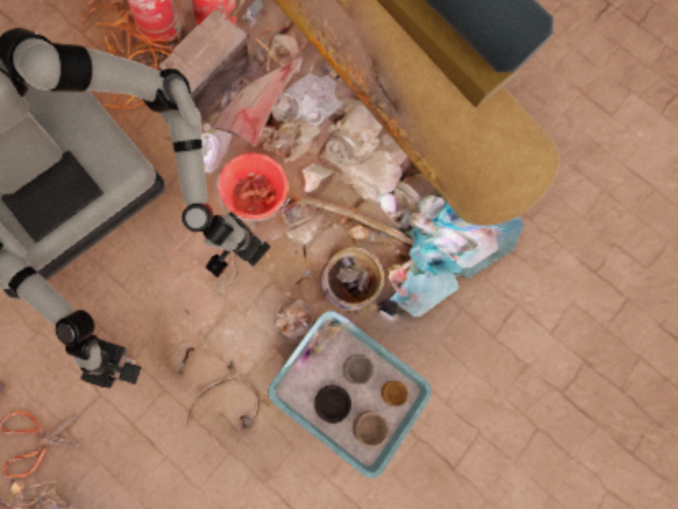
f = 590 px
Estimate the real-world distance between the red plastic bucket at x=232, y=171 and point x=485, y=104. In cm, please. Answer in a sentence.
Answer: My estimate is 68 centimetres.
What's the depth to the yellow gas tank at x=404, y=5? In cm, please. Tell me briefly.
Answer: About 138 centimetres.
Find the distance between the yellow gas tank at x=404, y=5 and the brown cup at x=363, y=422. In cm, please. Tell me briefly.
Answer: About 100 centimetres apart.
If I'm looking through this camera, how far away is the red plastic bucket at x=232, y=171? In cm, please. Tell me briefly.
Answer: Roughly 160 centimetres from the viewpoint.
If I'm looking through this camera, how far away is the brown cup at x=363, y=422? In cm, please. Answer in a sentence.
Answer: The depth is 147 centimetres.
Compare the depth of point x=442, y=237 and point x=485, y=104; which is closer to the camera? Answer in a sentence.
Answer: Point x=485, y=104 is closer to the camera.
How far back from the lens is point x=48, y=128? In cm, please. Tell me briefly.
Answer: About 147 centimetres.
